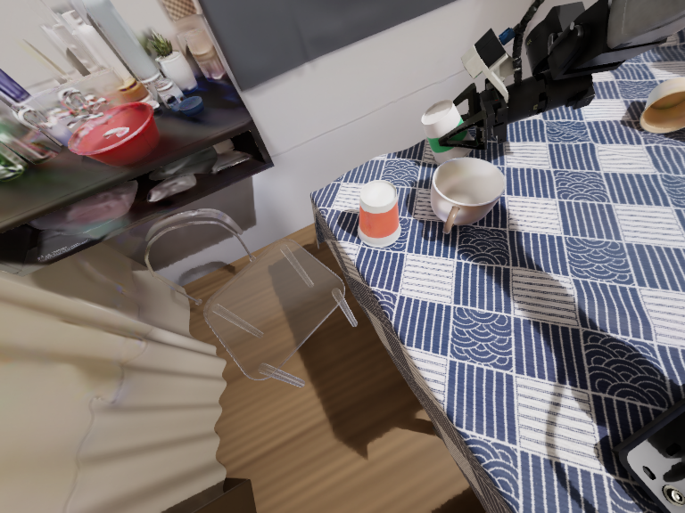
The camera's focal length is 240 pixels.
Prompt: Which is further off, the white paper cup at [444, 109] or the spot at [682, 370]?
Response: The white paper cup at [444, 109].

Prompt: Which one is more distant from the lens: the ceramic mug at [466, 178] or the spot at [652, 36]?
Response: The ceramic mug at [466, 178].

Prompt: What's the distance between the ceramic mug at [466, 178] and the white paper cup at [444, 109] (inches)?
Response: 4.8 inches.

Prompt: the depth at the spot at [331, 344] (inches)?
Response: 42.5 inches.

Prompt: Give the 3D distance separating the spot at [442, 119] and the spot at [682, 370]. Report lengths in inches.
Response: 17.4 inches.

